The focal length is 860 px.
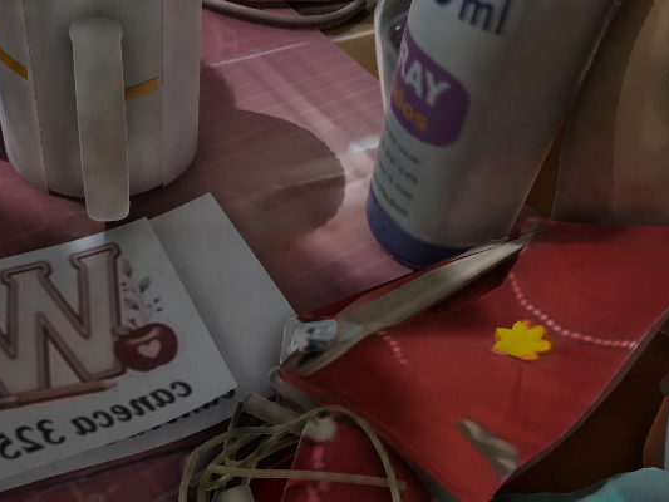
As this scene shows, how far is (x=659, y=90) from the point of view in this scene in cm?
25.6

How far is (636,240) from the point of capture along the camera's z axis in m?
0.287

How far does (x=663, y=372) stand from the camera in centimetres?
32.4

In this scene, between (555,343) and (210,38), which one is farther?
(210,38)

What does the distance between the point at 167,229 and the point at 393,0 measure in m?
0.123

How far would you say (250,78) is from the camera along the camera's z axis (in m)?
0.411

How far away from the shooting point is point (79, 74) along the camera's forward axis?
26.6cm

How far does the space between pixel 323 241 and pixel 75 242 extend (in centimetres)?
9.5

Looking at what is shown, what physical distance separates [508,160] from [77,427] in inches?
6.55

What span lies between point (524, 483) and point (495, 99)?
0.409ft

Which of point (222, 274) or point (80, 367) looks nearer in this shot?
point (80, 367)

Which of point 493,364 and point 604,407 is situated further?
point 604,407

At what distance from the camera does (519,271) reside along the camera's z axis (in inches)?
11.97

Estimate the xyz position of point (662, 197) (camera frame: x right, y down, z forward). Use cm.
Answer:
(10.5, -1.7, 27.9)

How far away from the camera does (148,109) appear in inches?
12.47

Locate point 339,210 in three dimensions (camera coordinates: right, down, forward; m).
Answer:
(0.002, -0.017, 0.356)

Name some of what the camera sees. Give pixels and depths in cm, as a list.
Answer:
- red pouch [584, 298]: 28.4 cm
- white printed sheet [65, 362]: 28.2 cm
- off-white cord [259, 407]: 26.6 cm

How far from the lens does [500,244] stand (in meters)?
0.310
